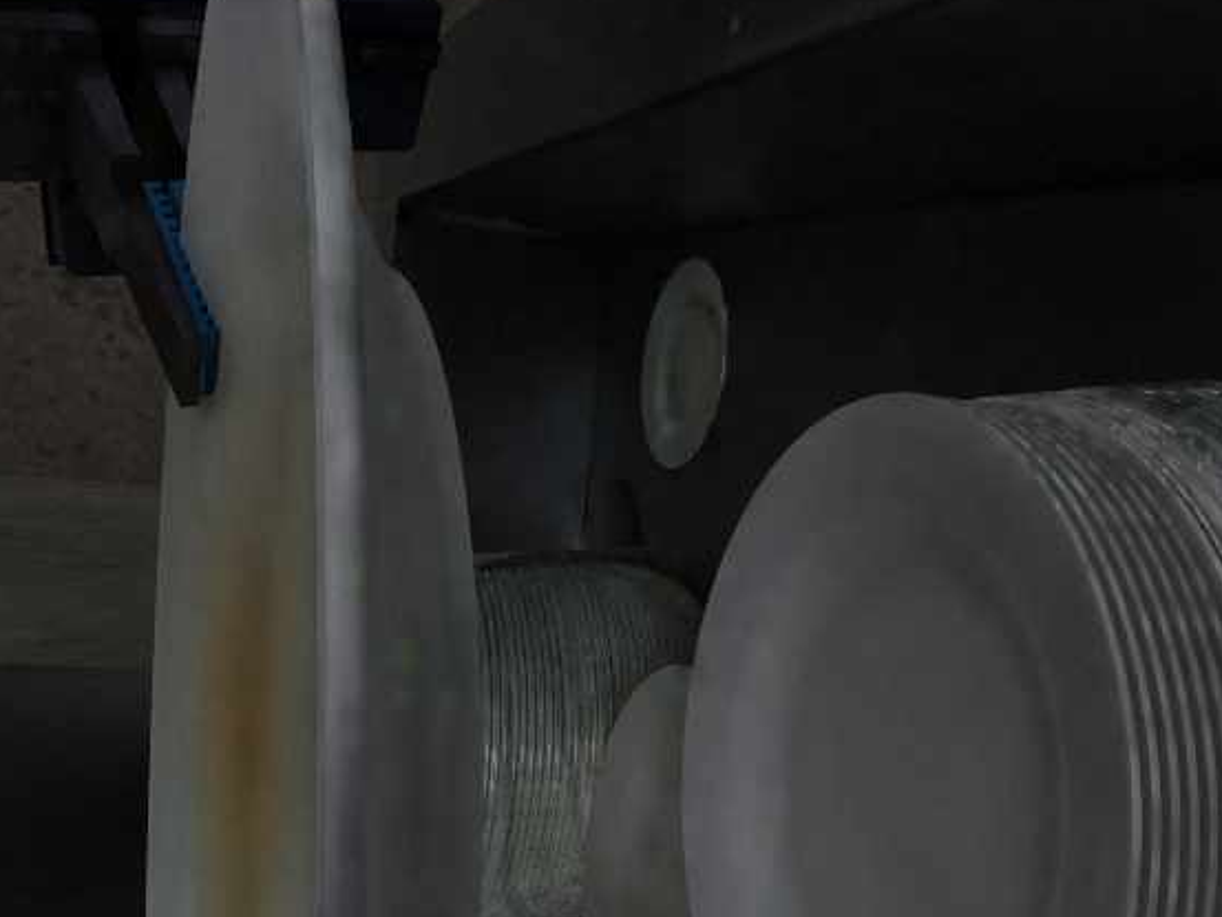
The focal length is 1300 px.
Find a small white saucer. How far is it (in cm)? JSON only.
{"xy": [677, 341], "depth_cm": 94.1}
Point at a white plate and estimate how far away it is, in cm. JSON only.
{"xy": [904, 708], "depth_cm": 41.3}
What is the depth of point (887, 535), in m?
0.423
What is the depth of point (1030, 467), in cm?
33.6
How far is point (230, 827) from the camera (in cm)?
27.4
